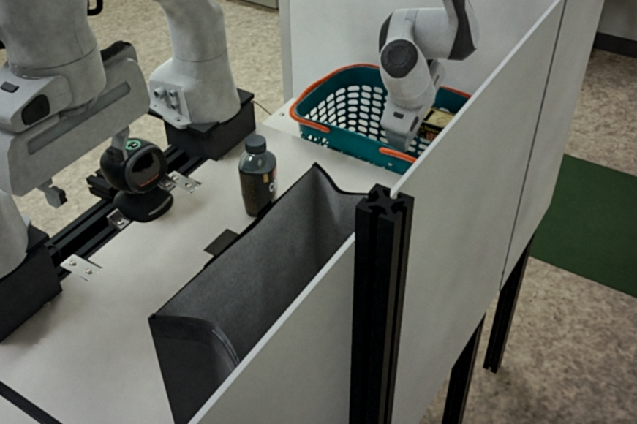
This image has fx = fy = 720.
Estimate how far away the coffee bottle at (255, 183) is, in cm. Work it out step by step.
True size ≈ 7.1 cm
Edges: (240, 185), (277, 181)
Size in pixels = √((277 − 240)² + (185 − 181)²) = 37 px
Distance = focal length × true size / size in pixels = 720 × 7.1 / 37 = 138.2 cm
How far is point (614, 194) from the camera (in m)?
2.56
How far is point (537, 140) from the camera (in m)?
1.24
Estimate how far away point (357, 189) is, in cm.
141.3
